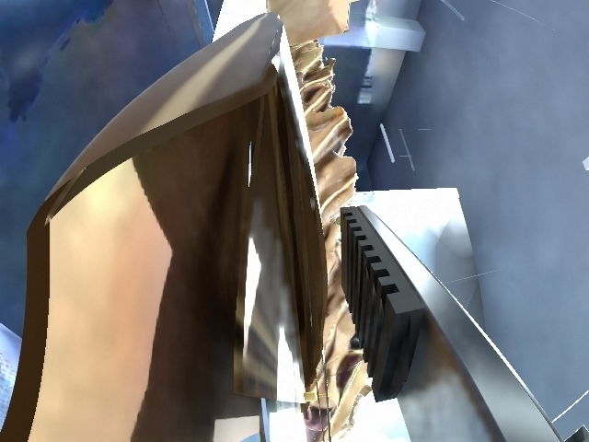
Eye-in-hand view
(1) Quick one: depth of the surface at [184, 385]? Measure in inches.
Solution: 1.1
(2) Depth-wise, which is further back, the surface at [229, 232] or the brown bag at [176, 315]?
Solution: surface at [229, 232]
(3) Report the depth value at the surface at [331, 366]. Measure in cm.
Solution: 44.4
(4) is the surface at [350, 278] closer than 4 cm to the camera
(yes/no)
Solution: No.
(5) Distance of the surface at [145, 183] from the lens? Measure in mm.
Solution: 24
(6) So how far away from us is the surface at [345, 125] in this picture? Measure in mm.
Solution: 596
